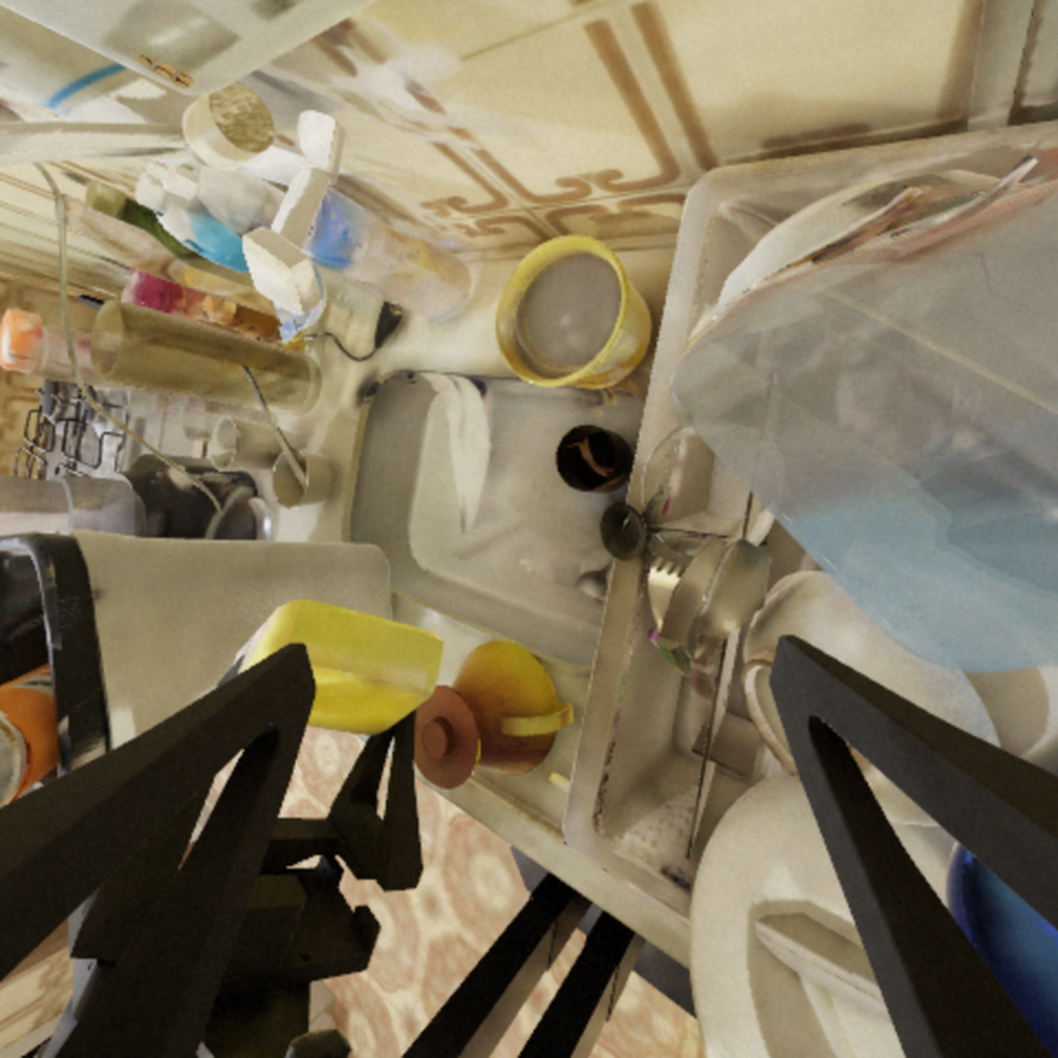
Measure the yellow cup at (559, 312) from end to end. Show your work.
True span ≈ 12.6 cm
Edge pixels: (496, 312), (650, 312)
Span in pixels = 650 − 496 = 154 px
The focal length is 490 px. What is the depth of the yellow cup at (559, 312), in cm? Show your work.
Depth = focal length × true span / span in pixels = 490 × 12.6 / 154 = 40.1 cm
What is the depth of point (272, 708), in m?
0.089
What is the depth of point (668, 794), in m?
0.340
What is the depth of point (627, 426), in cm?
57.3
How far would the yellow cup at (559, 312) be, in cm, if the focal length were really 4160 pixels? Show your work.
Depth = focal length × true span / span in pixels = 4160 × 12.6 / 154 = 340.4 cm
